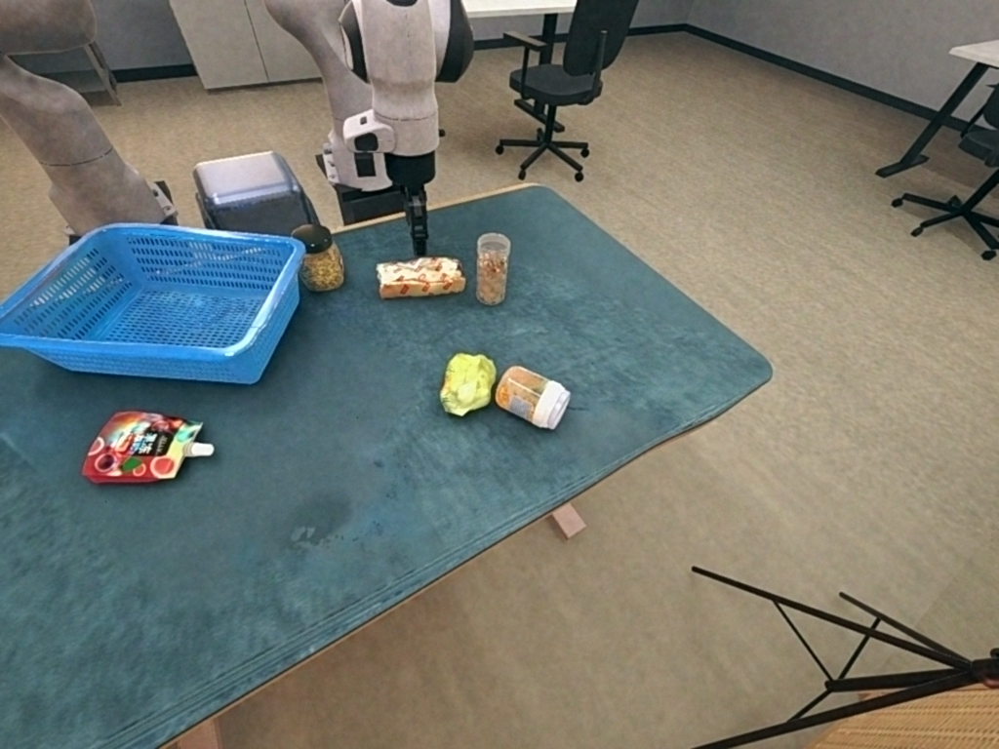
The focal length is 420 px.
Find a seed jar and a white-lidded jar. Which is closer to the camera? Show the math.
Seed jar: pixel (330, 260), depth: about 73.9 cm
White-lidded jar: pixel (515, 385), depth: about 59.4 cm
Depths: 59.4 < 73.9
Closer to the camera: white-lidded jar
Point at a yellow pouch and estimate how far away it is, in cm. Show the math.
Position in the image: (464, 374)
Endpoints: (460, 415), (475, 356)
Apparent size = sqrt((475 - 460)^2 + (415 - 356)^2) = 61 px
Physical size: about 9.3 cm
Depth = focal length * physical size / apparent size = 420 * 9.3 / 61 = 64.0 cm
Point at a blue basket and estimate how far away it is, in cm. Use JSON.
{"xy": [81, 354], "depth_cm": 57.4}
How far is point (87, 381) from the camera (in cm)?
62.2
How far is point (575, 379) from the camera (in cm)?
68.9
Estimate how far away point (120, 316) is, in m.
0.700
